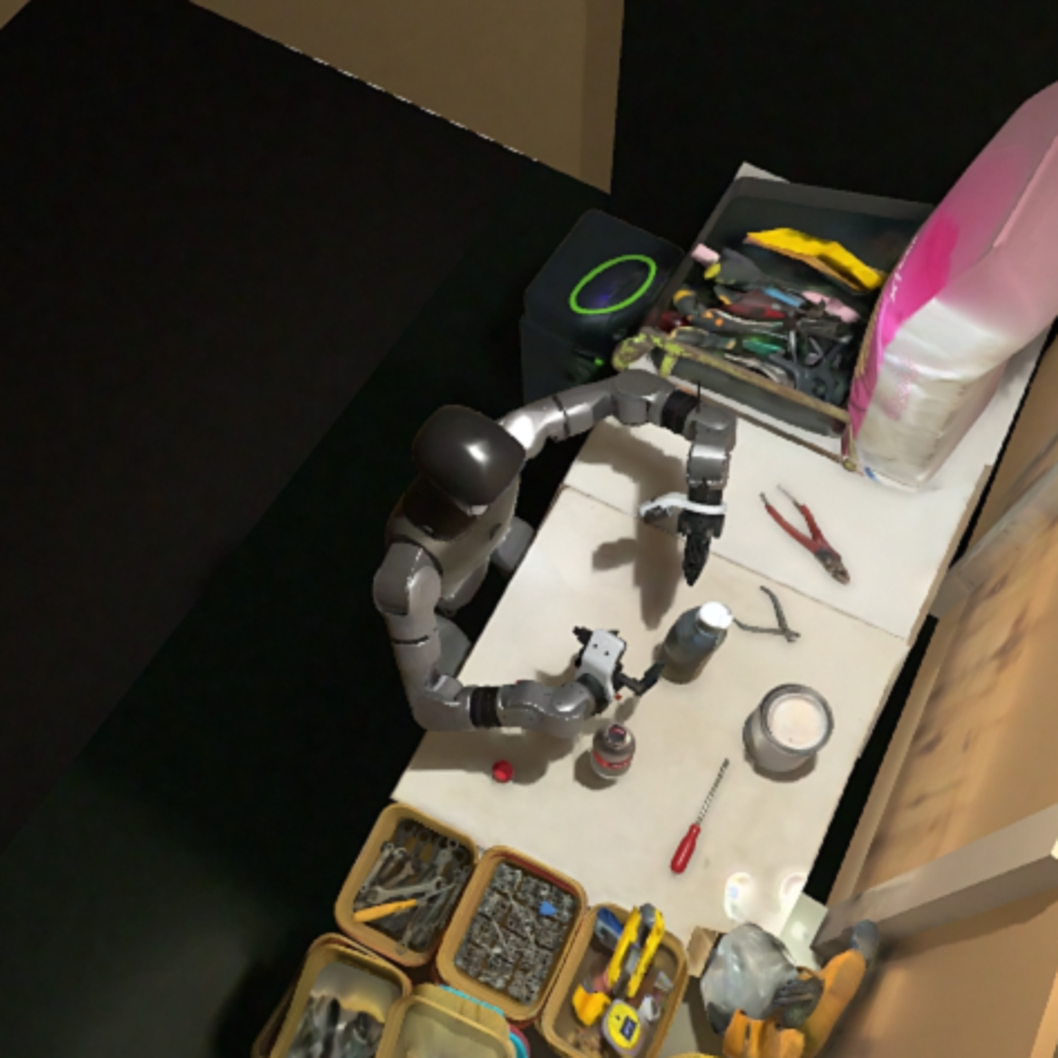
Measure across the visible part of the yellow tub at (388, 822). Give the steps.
Physical size ≈ 20.5 cm
Edges: (373, 950), (438, 821)
Size in the image = √((438 - 373)² + (950 - 821)²) = 144 px
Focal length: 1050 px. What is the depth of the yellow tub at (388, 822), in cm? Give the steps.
Depth = focal length · physical size / size in the image = 1050 · 20.5 / 144 = 149.5 cm
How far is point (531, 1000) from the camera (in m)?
1.500
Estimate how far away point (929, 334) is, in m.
1.441
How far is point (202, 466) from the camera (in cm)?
276.6
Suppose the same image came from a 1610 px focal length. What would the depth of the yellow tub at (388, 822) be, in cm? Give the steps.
Depth = focal length · physical size / size in the image = 1610 · 20.5 / 144 = 229.2 cm
